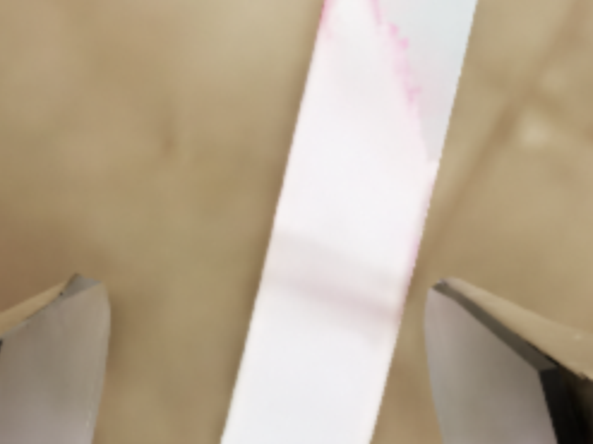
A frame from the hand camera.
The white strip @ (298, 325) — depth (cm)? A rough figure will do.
Estimated at 19 centimetres.
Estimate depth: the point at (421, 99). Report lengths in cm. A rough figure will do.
19 centimetres, roughly.
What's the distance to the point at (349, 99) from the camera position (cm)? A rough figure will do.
Looks like 19 centimetres.
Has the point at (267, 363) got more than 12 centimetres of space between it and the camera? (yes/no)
Yes
